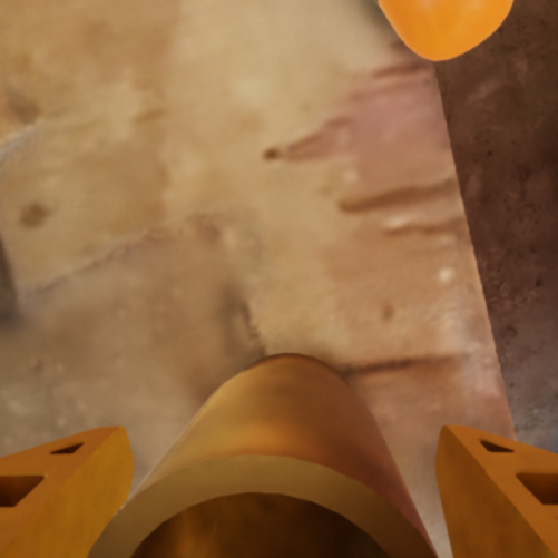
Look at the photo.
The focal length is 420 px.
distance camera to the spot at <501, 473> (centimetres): 6.7
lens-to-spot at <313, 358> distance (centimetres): 10.8
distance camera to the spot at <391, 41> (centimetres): 10.8
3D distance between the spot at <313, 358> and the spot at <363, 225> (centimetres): 3.6
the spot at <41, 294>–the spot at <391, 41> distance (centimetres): 11.2
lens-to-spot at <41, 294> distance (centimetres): 11.5
